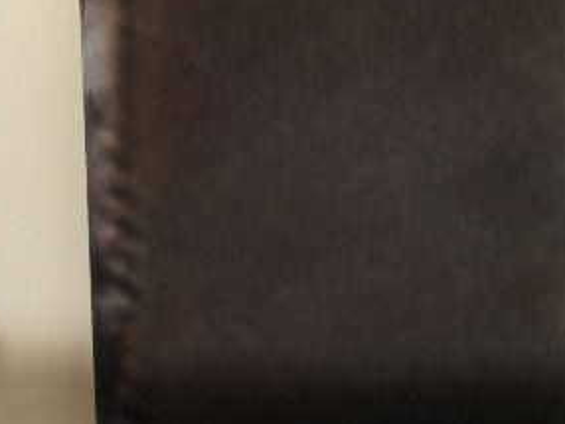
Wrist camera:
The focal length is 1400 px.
**i need the depth for the spot at pixel <321, 212>**
The camera is 13.3cm from the spot at pixel <321, 212>.

**i need the depth for the spot at pixel <484, 275>**
The camera is 13.5cm from the spot at pixel <484, 275>.

**i need the depth for the spot at pixel <54, 22>**
The camera is 15.7cm from the spot at pixel <54, 22>.

**i need the depth for the spot at pixel <198, 212>**
The camera is 13.3cm from the spot at pixel <198, 212>.

**i need the depth for the spot at pixel <182, 142>**
The camera is 13.1cm from the spot at pixel <182, 142>.

**i need the depth for the spot at pixel <74, 85>**
The camera is 15.8cm from the spot at pixel <74, 85>.

**If I'm looking through this camera, how far away is the spot at pixel <113, 365>?**
Close to 13.6cm.

